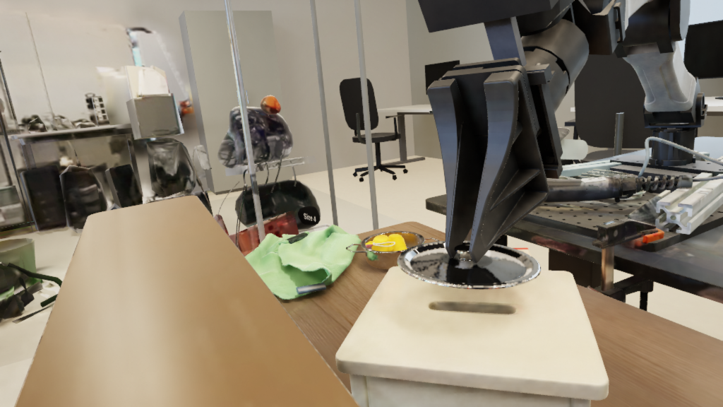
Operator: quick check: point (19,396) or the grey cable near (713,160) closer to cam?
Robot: Point (19,396).
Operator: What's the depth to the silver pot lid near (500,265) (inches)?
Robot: 12.3 inches.
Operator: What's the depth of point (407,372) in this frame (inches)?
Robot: 10.2 inches.
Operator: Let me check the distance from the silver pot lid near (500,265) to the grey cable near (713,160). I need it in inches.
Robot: 20.0 inches.
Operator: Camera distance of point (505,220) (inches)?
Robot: 12.9 inches.
